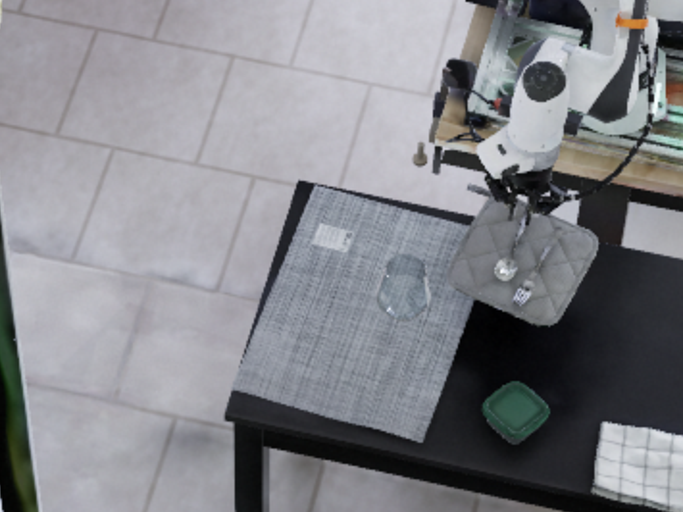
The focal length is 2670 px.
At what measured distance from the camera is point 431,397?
4.377 metres

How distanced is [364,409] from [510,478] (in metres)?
0.266

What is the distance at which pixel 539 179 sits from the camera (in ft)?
13.919

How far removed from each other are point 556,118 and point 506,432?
0.533 metres

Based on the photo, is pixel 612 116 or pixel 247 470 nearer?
pixel 612 116

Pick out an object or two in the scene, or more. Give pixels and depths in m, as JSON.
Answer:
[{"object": "grey pot holder", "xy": [470, 260], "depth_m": 4.402}, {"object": "clear stemless glass", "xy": [412, 291], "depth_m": 4.385}, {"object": "white checked towel", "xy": [662, 480], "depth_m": 4.281}]

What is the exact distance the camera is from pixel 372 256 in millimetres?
4543

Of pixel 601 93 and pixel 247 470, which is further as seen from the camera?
pixel 247 470

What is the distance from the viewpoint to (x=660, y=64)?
4762 millimetres

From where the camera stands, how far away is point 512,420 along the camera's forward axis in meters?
4.317

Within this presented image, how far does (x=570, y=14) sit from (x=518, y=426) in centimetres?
87.9

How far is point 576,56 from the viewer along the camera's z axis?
13.655 feet

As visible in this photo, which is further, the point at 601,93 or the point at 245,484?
the point at 245,484

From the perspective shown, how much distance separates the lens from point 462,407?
4.372 m

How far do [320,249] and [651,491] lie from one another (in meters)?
0.716

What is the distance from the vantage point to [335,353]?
4.426m

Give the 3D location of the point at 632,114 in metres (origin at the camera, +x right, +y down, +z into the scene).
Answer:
(0.506, -0.247, 4.653)

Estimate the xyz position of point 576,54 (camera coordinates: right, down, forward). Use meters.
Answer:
(0.366, -0.314, 4.165)
